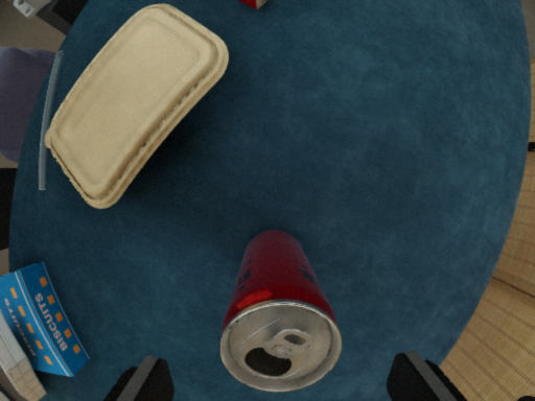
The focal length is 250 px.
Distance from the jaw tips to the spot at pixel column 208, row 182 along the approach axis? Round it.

6 inches

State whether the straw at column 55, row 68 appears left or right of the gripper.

left

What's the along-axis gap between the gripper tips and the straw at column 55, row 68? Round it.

6 inches

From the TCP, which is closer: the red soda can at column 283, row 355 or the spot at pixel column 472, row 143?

the red soda can at column 283, row 355

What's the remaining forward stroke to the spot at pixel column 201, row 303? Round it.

6 inches

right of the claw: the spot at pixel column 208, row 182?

no

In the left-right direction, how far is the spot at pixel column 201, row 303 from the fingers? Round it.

3 inches left

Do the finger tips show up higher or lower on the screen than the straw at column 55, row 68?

lower

